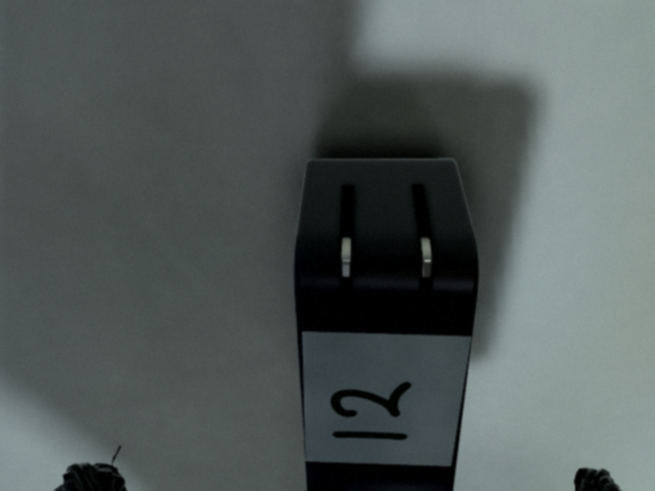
Is the point at (625, 450) on the gripper's right or left side?
=> right
Looking at this frame, how far are the fingertips from the point at (473, 176) (inches)?
=> 2.9
I need the distance from the fingertips to the point at (257, 301). Answer in inches.
=> 2.9
Estimate how much forward motion is left before the fingertips draw level with the point at (625, 450). Answer in inches.
=> 3.0
